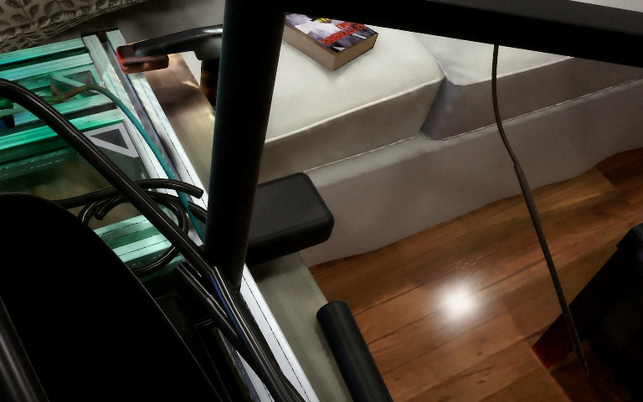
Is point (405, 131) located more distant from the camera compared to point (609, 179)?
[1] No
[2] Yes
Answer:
1
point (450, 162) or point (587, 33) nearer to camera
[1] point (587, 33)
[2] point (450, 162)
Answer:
1
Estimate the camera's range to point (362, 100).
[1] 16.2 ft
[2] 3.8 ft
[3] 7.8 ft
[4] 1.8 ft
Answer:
2
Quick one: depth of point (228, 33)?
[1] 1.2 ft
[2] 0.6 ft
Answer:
1
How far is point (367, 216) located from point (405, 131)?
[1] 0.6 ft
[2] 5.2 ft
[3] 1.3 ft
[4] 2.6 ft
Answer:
1
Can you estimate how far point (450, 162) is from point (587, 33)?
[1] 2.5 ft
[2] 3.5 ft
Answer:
2
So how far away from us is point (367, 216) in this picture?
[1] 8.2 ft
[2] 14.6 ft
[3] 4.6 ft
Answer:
3
